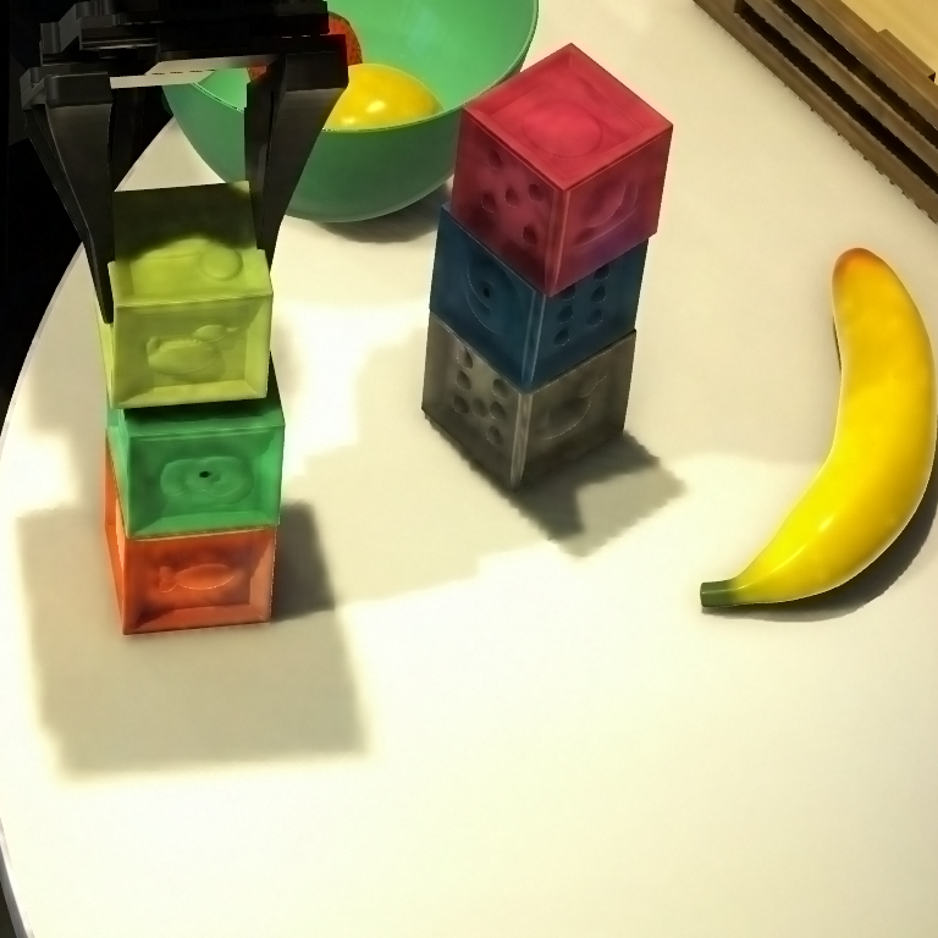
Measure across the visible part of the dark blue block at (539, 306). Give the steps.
Actual size: about 7.6 cm
Endpoints: (431, 286), (635, 325)
Apparent size = sqrt((635 - 431)^2 + (325 - 286)^2) = 208 px
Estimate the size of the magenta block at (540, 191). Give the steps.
Actual size: about 7.5 cm
Endpoints: (492, 249), (627, 88)
Apparent size = sqrt((627 - 492)^2 + (249 - 88)^2) = 210 px
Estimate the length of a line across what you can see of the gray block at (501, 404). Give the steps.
Actual size: about 7.6 cm
Endpoints: (422, 397), (625, 415)
Apparent size = sqrt((625 - 422)^2 + (415 - 397)^2) = 204 px
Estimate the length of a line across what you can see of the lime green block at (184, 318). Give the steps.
Actual size: about 7.3 cm
Endpoints: (174, 187), (192, 402)
Apparent size = sqrt((192 - 174)^2 + (402 - 187)^2) = 216 px
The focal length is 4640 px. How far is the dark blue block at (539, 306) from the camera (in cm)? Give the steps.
Distance = focal length * actual size / apparent size = 4640 * 7.6 / 208 = 169.5 cm
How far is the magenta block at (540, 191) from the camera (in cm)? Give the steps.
Distance = focal length * actual size / apparent size = 4640 * 7.5 / 210 = 165.7 cm
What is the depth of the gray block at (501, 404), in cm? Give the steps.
Distance = focal length * actual size / apparent size = 4640 * 7.6 / 204 = 172.9 cm
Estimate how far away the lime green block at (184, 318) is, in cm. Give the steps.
Distance = focal length * actual size / apparent size = 4640 * 7.3 / 216 = 156.8 cm
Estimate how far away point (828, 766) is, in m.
1.630
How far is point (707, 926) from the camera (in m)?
1.580
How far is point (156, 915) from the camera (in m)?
1.570
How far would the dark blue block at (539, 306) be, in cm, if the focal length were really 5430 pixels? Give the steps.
Distance = focal length * actual size / apparent size = 5430 * 7.6 / 208 = 198.4 cm
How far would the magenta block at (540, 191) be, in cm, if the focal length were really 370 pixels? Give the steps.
Distance = focal length * actual size / apparent size = 370 * 7.5 / 210 = 13.2 cm
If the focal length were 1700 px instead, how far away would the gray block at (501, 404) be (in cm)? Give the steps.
Distance = focal length * actual size / apparent size = 1700 * 7.6 / 204 = 63.3 cm
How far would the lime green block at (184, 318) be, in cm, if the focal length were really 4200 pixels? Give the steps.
Distance = focal length * actual size / apparent size = 4200 * 7.3 / 216 = 141.9 cm
